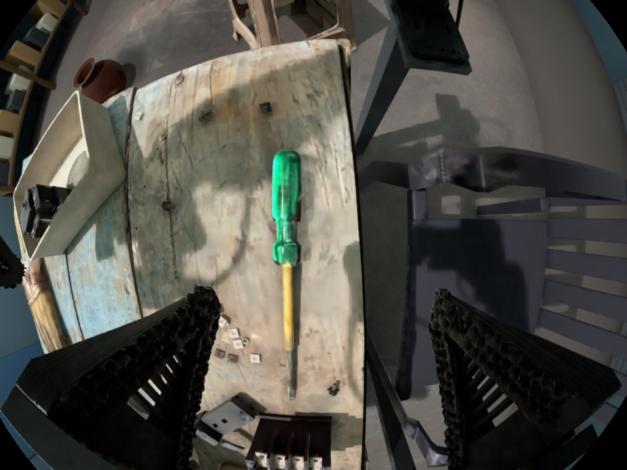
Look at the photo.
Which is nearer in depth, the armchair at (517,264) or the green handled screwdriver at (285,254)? The green handled screwdriver.
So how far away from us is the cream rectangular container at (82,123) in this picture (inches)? 6.3 inches.
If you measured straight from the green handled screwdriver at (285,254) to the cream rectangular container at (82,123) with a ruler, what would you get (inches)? 9.9 inches.
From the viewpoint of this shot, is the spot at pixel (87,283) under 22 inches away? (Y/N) Y.
